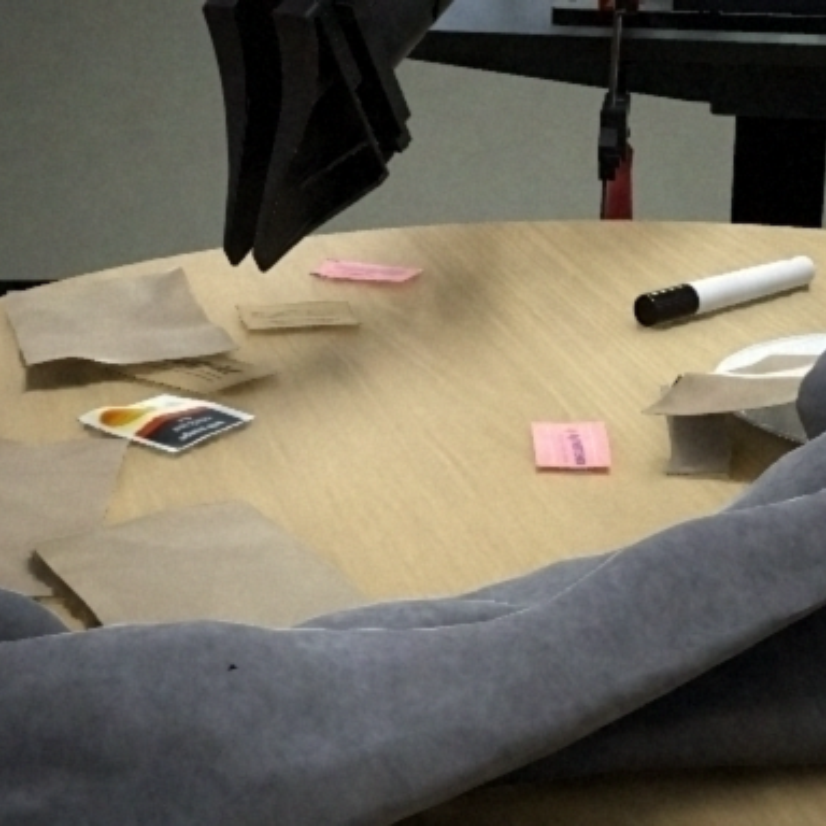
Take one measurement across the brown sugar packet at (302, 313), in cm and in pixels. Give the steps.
Real span ≈ 6.2 cm
Edge pixels: (241, 317), (352, 311)
Apparent span = √((352 - 241)² + (317 - 311)²) = 111 px
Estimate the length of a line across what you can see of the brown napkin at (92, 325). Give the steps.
Real span ≈ 10.1 cm
Edge pixels: (17, 336), (204, 309)
Apparent span = √((204 - 17)² + (336 - 309)²) = 189 px
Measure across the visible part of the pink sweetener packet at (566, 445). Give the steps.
Real span ≈ 3.5 cm
Edge pixels: (533, 445), (608, 445)
Apparent span = 608 - 533 = 75 px
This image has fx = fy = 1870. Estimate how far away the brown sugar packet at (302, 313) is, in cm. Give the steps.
Depth = focal length · real span / apparent span = 1870 · 6.2 / 111 = 104.5 cm
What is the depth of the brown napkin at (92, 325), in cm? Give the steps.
Depth = focal length · real span / apparent span = 1870 · 10.1 / 189 = 99.9 cm
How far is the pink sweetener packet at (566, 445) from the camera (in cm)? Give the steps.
Depth = focal length · real span / apparent span = 1870 · 3.5 / 75 = 87.3 cm
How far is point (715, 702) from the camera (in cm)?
58.8
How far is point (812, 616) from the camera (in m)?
0.612
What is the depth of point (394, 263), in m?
1.157
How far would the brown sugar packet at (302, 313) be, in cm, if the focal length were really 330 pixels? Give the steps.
Depth = focal length · real span / apparent span = 330 · 6.2 / 111 = 18.4 cm
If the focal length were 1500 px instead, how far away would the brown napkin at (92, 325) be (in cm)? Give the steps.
Depth = focal length · real span / apparent span = 1500 · 10.1 / 189 = 80.2 cm
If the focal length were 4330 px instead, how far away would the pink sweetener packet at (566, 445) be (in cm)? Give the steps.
Depth = focal length · real span / apparent span = 4330 · 3.5 / 75 = 202.1 cm
